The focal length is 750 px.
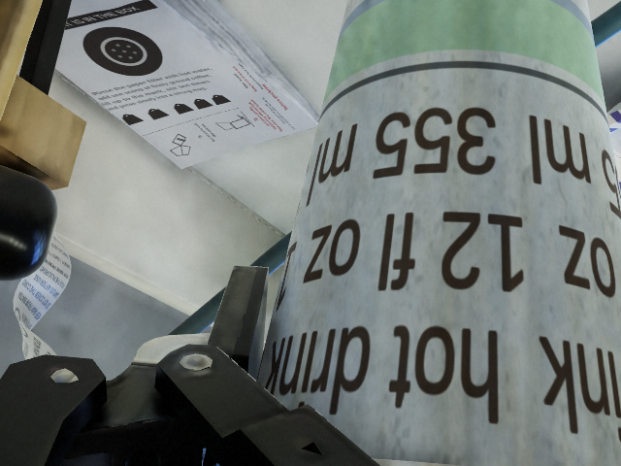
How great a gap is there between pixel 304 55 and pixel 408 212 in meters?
0.322

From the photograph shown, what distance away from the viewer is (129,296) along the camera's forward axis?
0.529m

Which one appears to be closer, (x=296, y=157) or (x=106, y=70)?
(x=106, y=70)

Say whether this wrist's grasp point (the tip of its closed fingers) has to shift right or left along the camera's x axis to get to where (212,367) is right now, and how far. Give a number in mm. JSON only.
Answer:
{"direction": "left", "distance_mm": 44}

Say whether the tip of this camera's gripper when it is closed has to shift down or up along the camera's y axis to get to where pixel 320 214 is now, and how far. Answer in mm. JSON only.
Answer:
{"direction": "up", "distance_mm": 20}

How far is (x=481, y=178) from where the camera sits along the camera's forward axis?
0.133 m

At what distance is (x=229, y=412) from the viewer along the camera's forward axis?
4.01 inches

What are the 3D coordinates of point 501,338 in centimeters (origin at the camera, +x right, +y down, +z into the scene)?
(3.1, 1.7, 11.9)

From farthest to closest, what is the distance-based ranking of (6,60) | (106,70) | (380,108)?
(106,70) > (6,60) > (380,108)

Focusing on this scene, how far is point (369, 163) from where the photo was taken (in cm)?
14.3

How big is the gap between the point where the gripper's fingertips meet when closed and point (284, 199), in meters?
0.442

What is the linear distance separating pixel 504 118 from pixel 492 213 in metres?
0.021

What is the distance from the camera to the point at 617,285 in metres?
0.133

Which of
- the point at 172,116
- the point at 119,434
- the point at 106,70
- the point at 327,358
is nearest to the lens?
the point at 119,434

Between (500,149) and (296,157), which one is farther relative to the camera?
(296,157)

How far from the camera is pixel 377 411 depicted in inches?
4.65

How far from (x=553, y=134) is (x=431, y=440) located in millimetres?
63

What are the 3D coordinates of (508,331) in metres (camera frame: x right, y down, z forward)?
(0.032, 0.016, 0.120)

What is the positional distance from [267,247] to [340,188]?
498 mm

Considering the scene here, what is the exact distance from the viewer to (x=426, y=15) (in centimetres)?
15.3

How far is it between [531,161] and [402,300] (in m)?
0.036

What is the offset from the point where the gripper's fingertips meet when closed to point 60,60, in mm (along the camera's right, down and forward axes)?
(-182, -121, 290)

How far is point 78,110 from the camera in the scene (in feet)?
1.601

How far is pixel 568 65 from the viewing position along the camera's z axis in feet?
0.494

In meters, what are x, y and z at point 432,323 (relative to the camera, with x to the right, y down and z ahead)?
(0.020, 0.015, 0.122)

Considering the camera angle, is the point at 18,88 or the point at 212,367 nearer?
the point at 212,367

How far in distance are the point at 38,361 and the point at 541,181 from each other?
0.089 m
